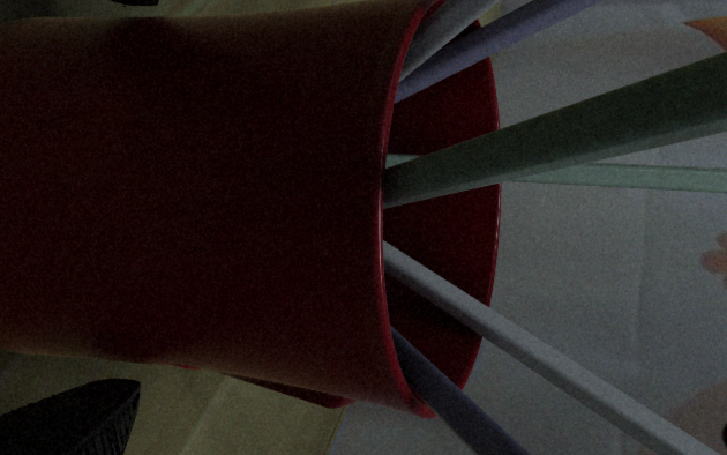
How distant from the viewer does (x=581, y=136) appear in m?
0.086

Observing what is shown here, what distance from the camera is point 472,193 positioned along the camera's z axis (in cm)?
20.4

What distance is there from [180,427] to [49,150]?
14.5cm

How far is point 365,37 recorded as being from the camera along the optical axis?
13.2 centimetres

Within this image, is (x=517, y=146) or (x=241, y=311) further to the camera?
(x=241, y=311)

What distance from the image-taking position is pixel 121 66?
0.153m

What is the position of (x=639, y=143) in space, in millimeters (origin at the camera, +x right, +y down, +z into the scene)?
(32, -10, 81)

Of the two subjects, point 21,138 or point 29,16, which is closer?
point 21,138

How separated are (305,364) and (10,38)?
0.341ft

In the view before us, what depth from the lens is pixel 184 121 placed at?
5.50 inches

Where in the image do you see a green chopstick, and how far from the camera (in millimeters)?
[617, 122], 81 millimeters

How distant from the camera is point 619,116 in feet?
0.266

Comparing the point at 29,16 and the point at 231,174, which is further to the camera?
the point at 29,16

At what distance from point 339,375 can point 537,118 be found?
0.069 meters

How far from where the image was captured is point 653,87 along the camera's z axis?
7.7cm

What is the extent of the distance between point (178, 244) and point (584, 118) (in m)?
0.083

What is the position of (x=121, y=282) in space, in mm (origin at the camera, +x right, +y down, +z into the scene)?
(-48, 11, 149)

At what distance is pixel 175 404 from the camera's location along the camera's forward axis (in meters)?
0.264
